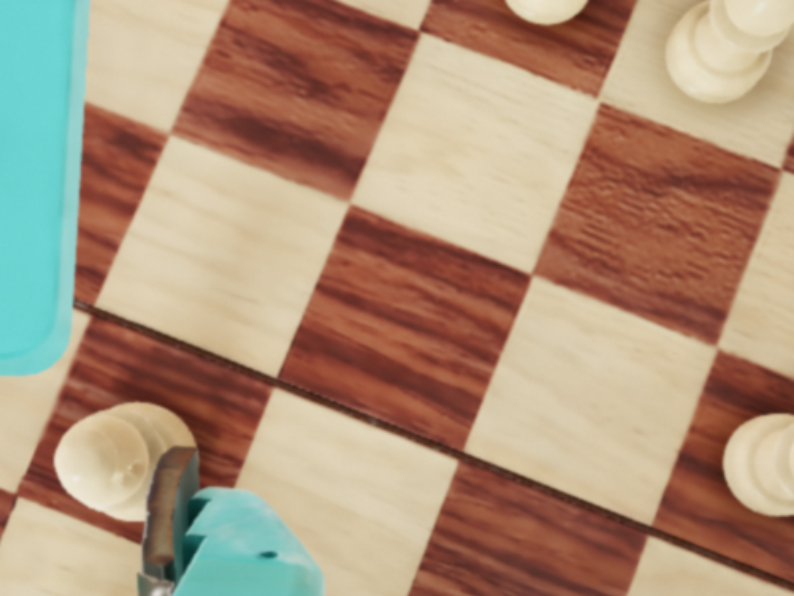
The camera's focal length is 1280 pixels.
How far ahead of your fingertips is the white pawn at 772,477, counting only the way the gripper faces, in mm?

40 mm

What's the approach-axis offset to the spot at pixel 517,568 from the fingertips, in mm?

44 mm

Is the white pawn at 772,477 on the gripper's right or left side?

right

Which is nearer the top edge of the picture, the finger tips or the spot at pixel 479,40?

the spot at pixel 479,40

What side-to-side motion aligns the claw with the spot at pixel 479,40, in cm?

right: 4.5 cm

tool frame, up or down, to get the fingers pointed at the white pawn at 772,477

down

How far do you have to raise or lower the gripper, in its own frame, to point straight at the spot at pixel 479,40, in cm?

up: 4.0 cm

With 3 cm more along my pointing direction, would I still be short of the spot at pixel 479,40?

yes

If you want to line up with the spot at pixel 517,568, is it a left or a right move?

right

